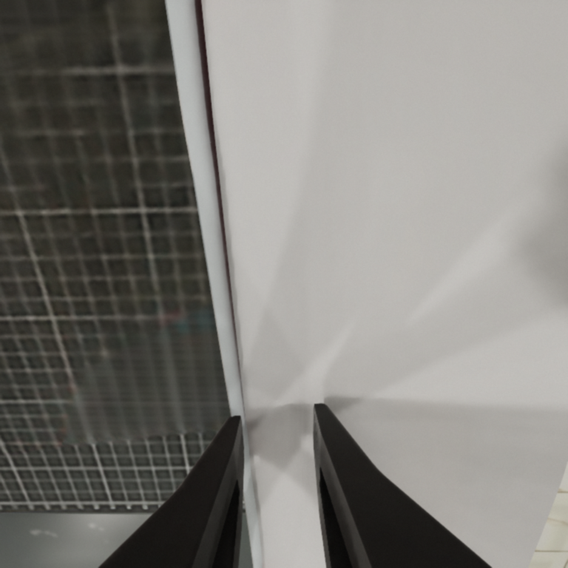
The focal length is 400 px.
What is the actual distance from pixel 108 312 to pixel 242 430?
0.347 ft

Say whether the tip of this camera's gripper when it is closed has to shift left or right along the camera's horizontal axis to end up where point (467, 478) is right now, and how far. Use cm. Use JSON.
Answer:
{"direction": "right", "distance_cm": 5.2}

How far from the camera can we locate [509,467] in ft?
0.343

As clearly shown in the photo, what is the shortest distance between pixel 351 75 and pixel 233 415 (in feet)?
0.264

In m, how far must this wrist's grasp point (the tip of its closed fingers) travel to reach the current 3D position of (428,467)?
0.044

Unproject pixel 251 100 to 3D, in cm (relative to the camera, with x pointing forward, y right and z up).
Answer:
(7.3, -0.6, 3.4)

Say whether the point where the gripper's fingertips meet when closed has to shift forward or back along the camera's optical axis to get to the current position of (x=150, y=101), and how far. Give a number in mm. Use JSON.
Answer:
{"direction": "forward", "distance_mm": 39}

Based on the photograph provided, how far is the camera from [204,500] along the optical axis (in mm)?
65

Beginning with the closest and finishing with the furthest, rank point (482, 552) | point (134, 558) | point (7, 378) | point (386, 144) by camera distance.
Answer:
point (134, 558) → point (386, 144) → point (482, 552) → point (7, 378)

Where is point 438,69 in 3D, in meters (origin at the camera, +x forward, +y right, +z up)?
(0.068, 0.027, 0.037)

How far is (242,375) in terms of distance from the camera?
3.95 inches

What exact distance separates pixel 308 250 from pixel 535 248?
4.6 cm

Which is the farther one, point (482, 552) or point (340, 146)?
point (482, 552)

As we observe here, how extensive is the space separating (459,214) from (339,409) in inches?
2.33

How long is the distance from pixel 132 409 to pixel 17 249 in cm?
9.5

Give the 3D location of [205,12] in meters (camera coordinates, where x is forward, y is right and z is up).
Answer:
(0.066, -0.013, 0.046)

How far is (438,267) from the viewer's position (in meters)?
0.084

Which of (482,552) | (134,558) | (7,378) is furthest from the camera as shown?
(7,378)

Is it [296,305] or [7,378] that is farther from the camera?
[7,378]

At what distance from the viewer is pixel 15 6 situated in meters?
0.131

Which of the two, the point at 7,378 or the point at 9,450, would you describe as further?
the point at 9,450

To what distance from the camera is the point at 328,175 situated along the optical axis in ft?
0.259

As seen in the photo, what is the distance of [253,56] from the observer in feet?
0.229

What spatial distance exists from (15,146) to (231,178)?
12.0 cm

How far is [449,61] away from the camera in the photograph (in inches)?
2.65

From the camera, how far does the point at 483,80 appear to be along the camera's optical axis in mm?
68

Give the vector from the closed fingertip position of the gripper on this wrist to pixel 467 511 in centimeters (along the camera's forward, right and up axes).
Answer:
(0.9, 5.4, -2.7)
